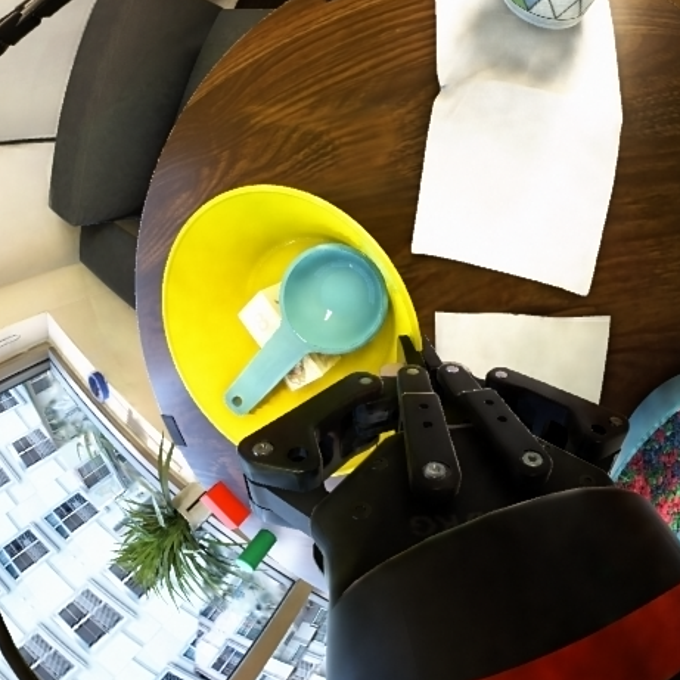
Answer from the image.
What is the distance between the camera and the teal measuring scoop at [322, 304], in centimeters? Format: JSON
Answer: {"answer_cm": 22.3}
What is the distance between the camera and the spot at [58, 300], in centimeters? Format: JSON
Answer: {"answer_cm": 103.8}
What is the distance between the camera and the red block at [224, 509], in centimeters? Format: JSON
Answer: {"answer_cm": 39.7}
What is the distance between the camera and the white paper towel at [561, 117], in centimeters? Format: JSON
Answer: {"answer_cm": 14.3}
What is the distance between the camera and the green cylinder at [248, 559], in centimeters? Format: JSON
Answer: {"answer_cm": 37.4}
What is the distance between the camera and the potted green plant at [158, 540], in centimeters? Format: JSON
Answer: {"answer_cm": 64.2}
